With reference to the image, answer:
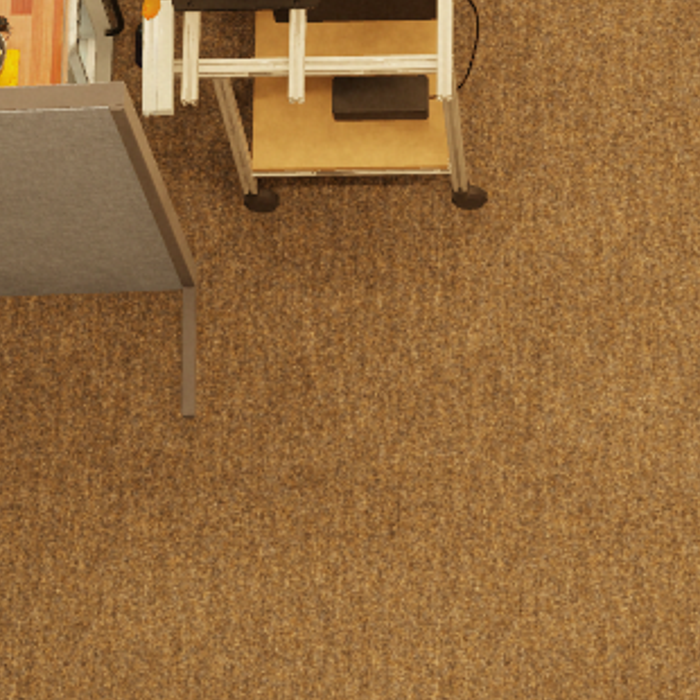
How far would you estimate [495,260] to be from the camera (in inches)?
192.66

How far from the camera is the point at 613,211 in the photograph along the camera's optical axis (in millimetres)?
4906

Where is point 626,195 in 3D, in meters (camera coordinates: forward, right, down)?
(4.913, 0.406, -0.227)

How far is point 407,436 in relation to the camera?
4.811 metres

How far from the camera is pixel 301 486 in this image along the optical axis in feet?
15.741

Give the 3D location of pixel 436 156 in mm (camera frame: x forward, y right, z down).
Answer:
(4772, 124, -276)

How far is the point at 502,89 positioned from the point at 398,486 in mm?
638

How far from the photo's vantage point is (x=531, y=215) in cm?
491.4

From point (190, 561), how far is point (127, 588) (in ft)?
0.322

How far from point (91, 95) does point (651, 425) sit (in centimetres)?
105.8

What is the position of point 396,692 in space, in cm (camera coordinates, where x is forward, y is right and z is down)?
(468.4, 6.5, 48.0)

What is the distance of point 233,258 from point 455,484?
0.482 metres

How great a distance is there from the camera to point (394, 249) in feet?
16.116

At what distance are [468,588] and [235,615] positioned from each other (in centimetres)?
33.2

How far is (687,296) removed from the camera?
4852 mm

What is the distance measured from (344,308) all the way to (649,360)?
451 mm

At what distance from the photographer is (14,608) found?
4768 millimetres

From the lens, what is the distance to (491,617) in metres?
4.710
